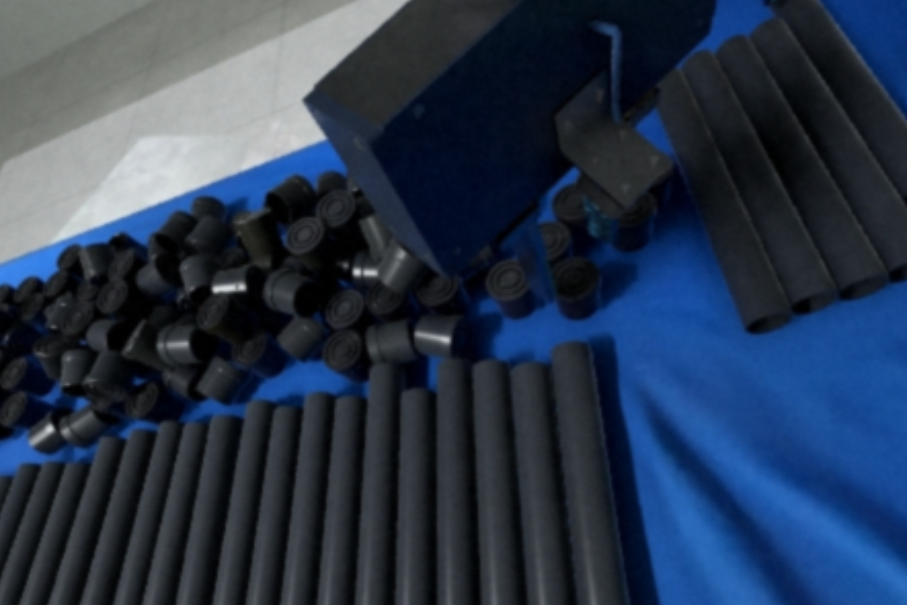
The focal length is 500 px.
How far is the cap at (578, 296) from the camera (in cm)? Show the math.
Actual size ≈ 4.2 cm
Opposite edges: (573, 256), (582, 319)
Size in pixels = √((582 - 573)² + (319 - 256)²) = 64 px
Depth = focal length × actual size / size in pixels = 500 × 4.2 / 64 = 32.8 cm
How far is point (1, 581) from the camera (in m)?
0.381
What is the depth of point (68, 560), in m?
0.367
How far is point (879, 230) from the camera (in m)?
0.279
